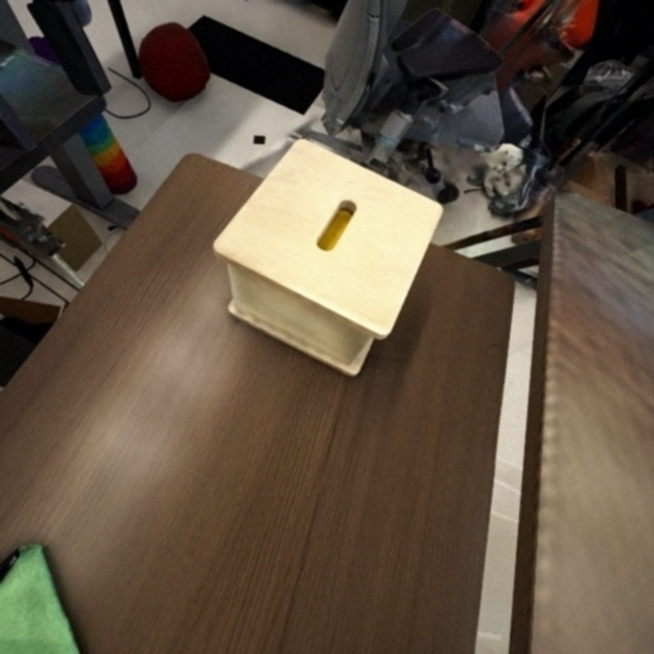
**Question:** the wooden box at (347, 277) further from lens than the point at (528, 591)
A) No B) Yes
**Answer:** B)

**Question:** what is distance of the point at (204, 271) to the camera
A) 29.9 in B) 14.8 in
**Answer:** B)

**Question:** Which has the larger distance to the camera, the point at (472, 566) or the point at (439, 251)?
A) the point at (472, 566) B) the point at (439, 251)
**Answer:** B)

